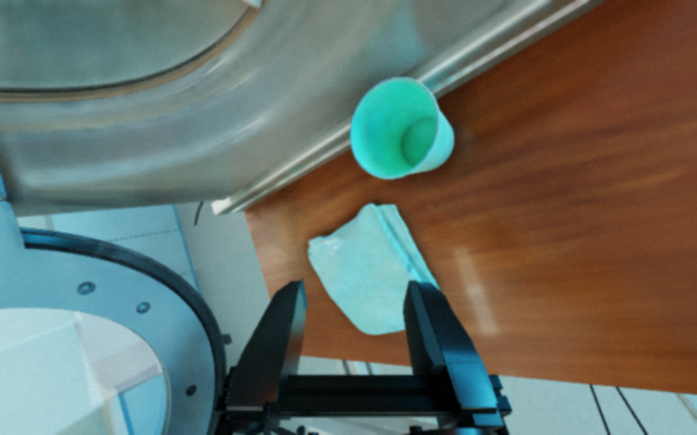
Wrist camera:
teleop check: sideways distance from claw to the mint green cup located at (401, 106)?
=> Right by 3.0 cm.
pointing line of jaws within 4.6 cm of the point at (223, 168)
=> No.
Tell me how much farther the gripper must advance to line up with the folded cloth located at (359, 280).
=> ~6.1 cm.
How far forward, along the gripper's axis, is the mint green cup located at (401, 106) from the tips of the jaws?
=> ~9.1 cm.
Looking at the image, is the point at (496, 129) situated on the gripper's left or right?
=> Right.
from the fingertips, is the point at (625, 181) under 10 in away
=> Yes.
